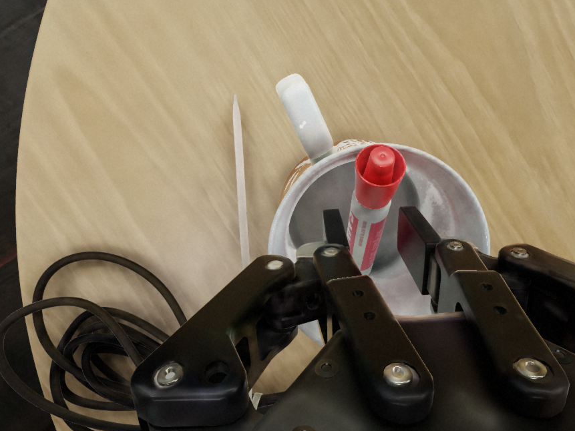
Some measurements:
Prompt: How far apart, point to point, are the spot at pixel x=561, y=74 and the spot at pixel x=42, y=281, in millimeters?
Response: 346 mm

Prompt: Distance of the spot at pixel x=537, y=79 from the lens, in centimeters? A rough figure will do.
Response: Estimated at 23 cm.

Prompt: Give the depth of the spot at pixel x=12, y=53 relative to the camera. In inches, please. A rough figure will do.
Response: Close to 37 in.

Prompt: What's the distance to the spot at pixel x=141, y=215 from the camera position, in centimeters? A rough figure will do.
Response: Roughly 25 cm.

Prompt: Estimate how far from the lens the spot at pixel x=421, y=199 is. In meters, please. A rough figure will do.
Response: 0.22 m from the camera.

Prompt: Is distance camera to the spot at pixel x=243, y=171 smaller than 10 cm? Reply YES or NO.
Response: NO

